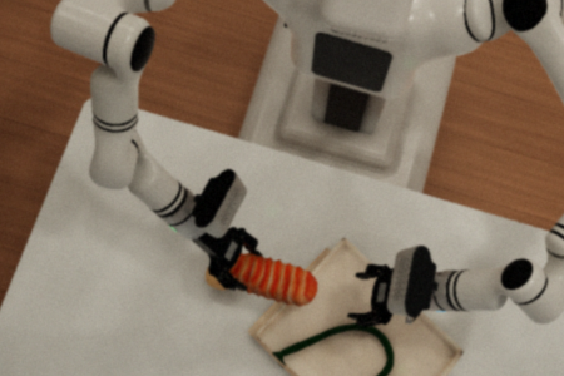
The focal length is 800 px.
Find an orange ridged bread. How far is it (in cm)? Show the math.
Position in the image: (256, 275)
Edge pixels: (267, 299), (279, 259)
Size in pixels = √((279 − 267)² + (299 − 259)²) = 42 px
Real size ≈ 6.9 cm
Depth = focal length × real size ÷ size in pixels = 800 × 6.9 ÷ 42 = 131.4 cm
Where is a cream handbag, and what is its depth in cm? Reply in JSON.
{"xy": [357, 327], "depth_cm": 144.7}
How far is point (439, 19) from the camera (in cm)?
113.8
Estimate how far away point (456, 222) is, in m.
1.58
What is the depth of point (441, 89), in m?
2.14
